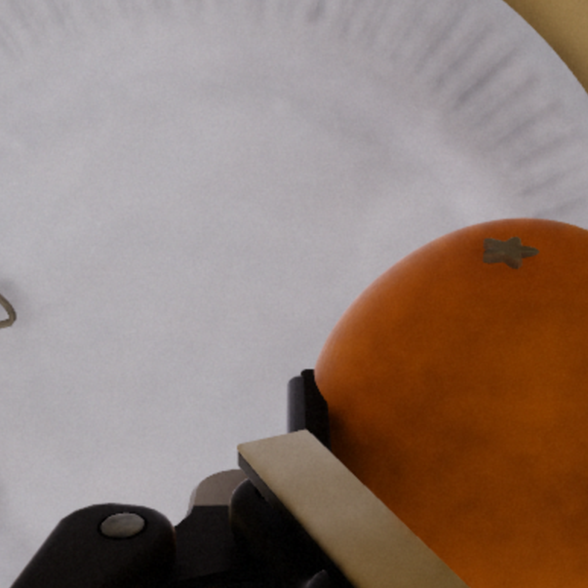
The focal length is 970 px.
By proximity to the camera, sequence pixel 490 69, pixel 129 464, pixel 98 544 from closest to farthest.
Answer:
pixel 98 544
pixel 490 69
pixel 129 464

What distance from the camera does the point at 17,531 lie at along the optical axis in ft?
0.88

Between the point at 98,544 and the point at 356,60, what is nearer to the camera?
the point at 98,544

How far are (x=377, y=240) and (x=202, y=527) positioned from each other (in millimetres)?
132

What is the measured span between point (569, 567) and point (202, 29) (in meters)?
0.14

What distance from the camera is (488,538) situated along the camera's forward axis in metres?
0.14

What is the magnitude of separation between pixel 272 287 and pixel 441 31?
0.08 m

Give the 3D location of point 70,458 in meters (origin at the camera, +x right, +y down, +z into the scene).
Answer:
(-0.059, 0.043, 0.262)

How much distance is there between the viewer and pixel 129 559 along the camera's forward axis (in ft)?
0.36

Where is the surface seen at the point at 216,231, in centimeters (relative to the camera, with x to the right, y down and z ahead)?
(-1.9, -1.6, 24.3)

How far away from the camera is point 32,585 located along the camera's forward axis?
104 millimetres

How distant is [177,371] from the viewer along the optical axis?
255mm

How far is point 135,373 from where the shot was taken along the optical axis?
0.835ft

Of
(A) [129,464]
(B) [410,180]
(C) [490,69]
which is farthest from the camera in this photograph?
(A) [129,464]

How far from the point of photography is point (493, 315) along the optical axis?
139 mm

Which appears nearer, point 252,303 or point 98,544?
point 98,544

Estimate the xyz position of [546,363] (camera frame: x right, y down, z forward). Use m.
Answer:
(0.036, 0.010, 0.135)

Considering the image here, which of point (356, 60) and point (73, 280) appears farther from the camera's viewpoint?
point (73, 280)

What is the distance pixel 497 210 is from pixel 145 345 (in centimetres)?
9.6

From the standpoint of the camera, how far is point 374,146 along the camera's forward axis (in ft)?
0.78

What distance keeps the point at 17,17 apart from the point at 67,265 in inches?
2.45

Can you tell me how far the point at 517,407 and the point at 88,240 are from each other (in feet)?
0.46

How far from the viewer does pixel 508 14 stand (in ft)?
0.70
